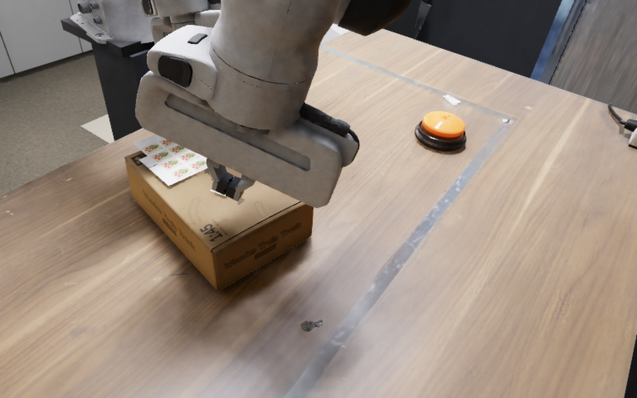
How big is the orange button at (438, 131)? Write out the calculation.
Physical span ≈ 8.4 cm
Edges: (414, 131), (465, 131)
Apparent span = 465 - 414 = 51 px
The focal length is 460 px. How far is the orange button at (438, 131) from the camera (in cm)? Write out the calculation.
Distance from the camera = focal length · physical span / apparent span = 460 · 8.4 / 51 = 75.8 cm
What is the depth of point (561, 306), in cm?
55.2
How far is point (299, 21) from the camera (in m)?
0.319
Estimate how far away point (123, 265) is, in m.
0.541
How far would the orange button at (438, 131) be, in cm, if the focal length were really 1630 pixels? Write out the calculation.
Distance from the camera = focal length · physical span / apparent span = 1630 · 8.4 / 51 = 268.5 cm
